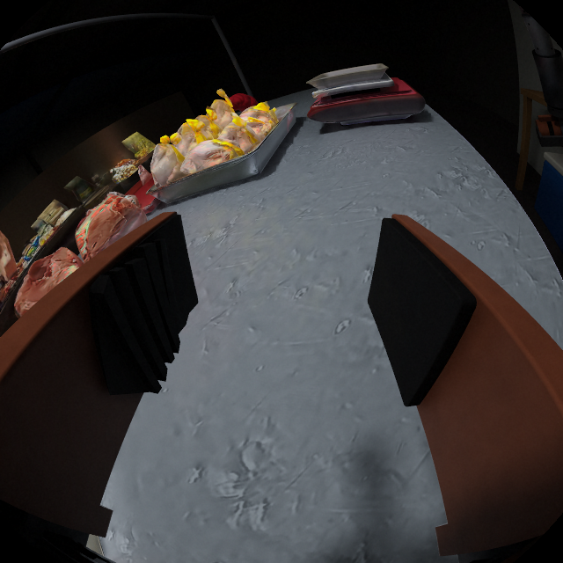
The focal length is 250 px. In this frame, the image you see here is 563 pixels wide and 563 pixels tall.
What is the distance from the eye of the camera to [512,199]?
0.729ft

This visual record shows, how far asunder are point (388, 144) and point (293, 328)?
1.362 ft

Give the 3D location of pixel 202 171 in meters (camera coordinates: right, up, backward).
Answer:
(-0.168, 0.235, -0.482)

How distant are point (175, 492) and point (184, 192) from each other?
599mm

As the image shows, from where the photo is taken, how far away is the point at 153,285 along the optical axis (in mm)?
43

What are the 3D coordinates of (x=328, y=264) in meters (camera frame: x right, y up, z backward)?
(0.051, 0.019, -0.268)

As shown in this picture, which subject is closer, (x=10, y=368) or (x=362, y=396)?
(x=10, y=368)

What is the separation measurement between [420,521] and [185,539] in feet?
0.61

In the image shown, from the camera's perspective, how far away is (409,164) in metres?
0.34

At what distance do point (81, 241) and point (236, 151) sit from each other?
39.5cm

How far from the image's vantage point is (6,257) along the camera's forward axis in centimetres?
34.1

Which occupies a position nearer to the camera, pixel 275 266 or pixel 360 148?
pixel 275 266

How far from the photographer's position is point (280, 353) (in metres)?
0.22

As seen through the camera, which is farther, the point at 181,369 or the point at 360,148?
the point at 360,148

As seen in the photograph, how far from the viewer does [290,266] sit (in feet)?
0.94

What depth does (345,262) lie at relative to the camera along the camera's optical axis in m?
0.26

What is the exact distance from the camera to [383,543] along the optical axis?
8.9 centimetres
